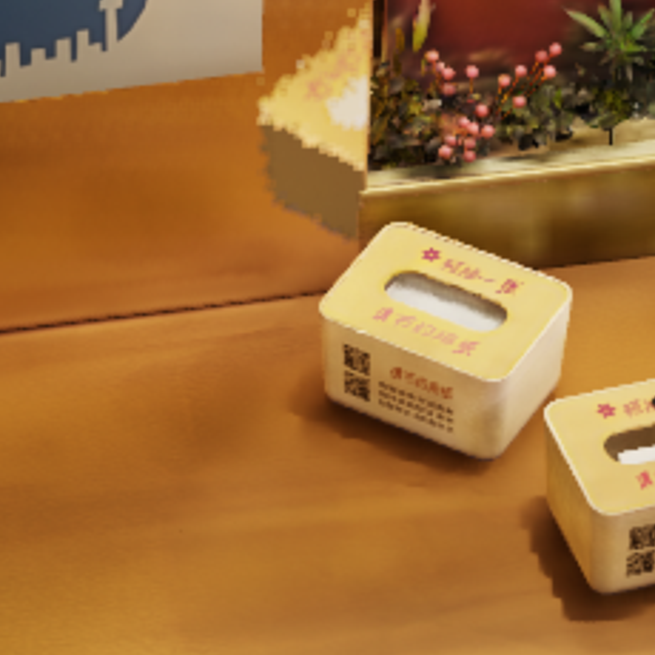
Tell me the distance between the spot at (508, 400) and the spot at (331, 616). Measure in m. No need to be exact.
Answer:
0.2 metres
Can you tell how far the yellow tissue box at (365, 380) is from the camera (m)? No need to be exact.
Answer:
4.4 metres
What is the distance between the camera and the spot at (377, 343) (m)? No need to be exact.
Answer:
4.4 metres
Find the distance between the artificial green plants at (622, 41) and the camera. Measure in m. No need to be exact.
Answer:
4.5 metres
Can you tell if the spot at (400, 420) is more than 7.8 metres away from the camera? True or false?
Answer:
False
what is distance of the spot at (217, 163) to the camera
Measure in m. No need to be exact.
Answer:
4.4 metres
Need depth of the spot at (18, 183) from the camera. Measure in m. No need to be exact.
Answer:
4.4 metres
